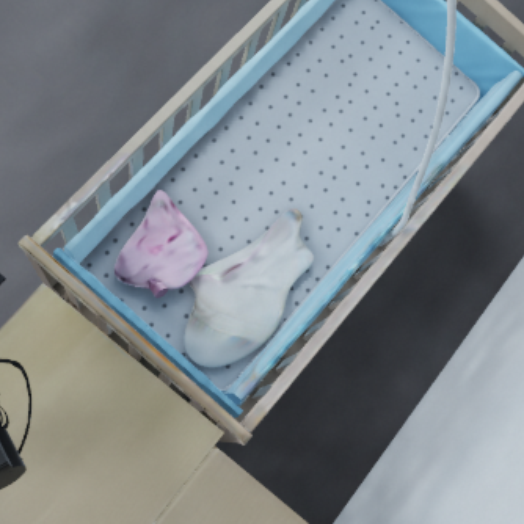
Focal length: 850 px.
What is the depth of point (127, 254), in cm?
168.9
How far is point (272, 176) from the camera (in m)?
1.831
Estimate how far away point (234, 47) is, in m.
1.696
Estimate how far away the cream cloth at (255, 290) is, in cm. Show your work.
True size ≈ 31.3 cm
Edges: (183, 340), (311, 252)
Size in pixels = √((311 - 183)² + (340 - 252)²) = 155 px
Depth = focal length · true size / size in pixels = 850 · 31.3 / 155 = 171.6 cm
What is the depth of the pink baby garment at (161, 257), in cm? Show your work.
True size ≈ 16.3 cm
Edges: (144, 287), (186, 218)
Size in pixels = √((186 - 144)² + (287 - 218)²) = 81 px
Depth = focal length · true size / size in pixels = 850 · 16.3 / 81 = 171.0 cm
